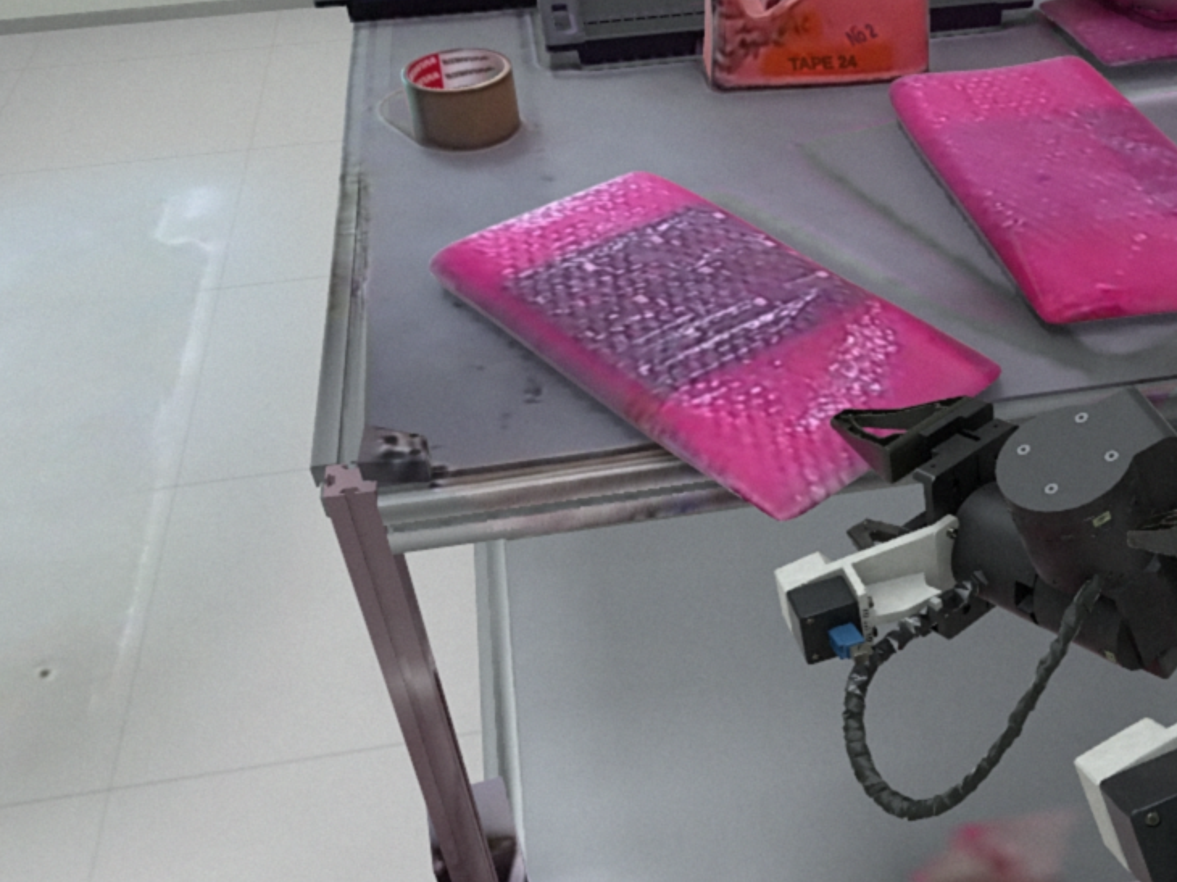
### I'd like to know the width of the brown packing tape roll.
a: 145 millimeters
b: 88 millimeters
b: 88 millimeters

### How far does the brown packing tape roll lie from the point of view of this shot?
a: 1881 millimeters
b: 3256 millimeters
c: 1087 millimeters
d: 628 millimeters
c: 1087 millimeters

